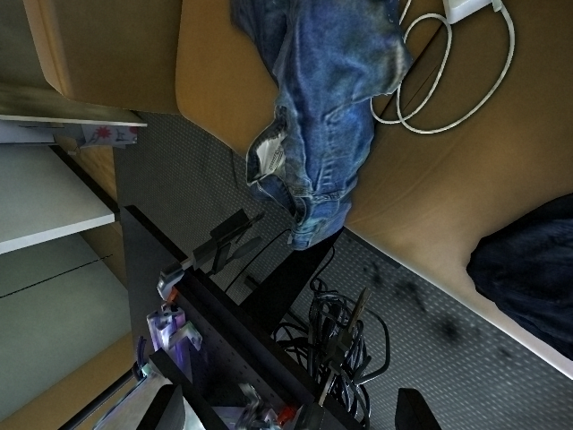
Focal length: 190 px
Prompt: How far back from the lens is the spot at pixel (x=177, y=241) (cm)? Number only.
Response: 177.8

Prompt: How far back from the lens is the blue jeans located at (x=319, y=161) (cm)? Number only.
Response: 30.2

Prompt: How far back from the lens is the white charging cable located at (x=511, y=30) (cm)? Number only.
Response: 25.5

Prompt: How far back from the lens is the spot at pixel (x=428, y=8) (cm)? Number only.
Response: 30.3

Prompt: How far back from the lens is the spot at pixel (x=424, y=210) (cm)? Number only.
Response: 34.2

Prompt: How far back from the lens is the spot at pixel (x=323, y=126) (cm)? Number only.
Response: 29.0

